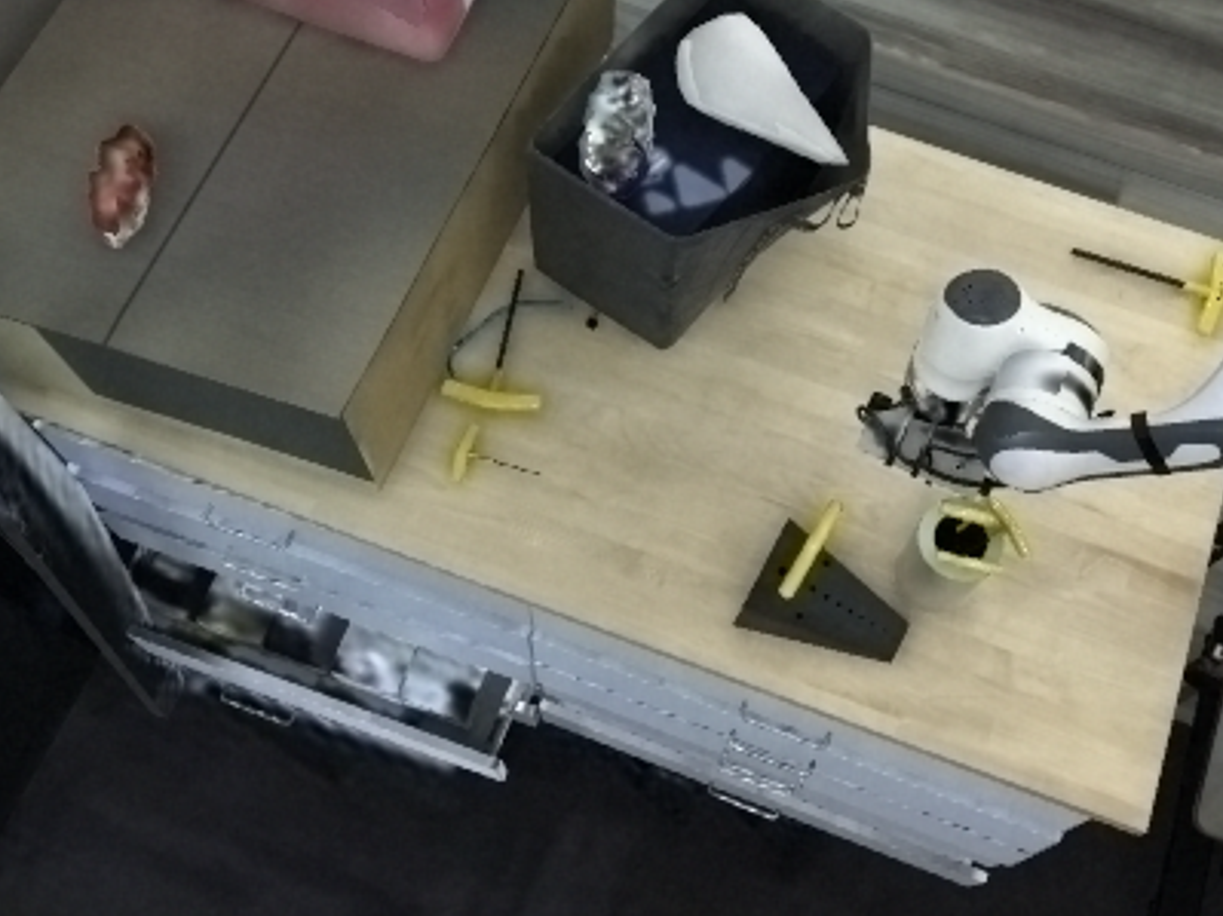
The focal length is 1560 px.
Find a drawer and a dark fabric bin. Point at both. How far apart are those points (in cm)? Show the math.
Drawer: pixel (878, 779), depth ~ 208.6 cm
Dark fabric bin: pixel (562, 228), depth ~ 194.2 cm
Difference in the image plane ~ 83.5 cm
Depth difference = 208.6 - 194.2 = 14.4 cm
Total distance = sqrt(difference in the image plane**2 + depth difference**2) = sqrt(83.5**2 + 14.4**2) = 84.7 cm
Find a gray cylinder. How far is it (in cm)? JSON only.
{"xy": [927, 586], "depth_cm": 185.7}
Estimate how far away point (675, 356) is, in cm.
206.8
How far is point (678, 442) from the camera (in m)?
2.02
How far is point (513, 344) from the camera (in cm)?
206.8
